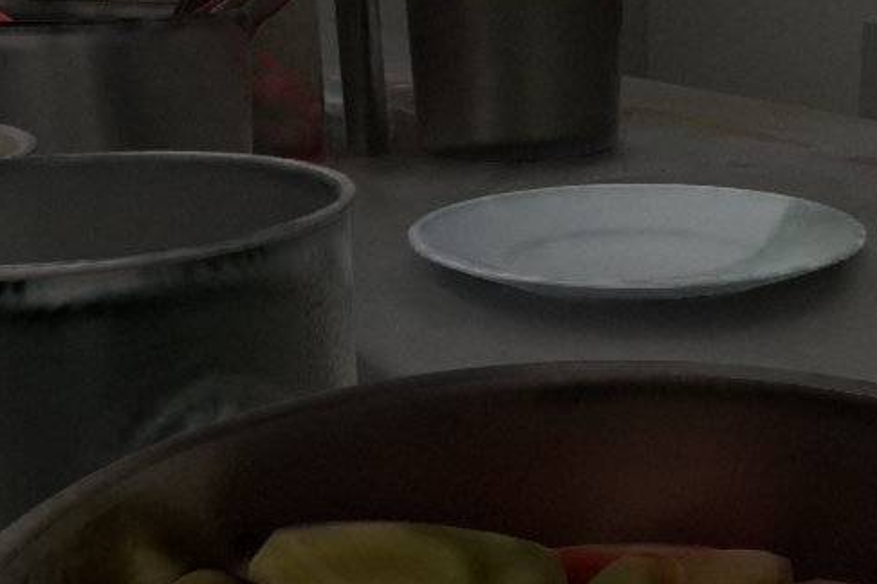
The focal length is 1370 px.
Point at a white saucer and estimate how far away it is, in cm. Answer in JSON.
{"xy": [681, 249], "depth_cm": 62.2}
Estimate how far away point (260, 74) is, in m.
0.792
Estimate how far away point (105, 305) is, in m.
0.237
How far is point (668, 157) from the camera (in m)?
0.877
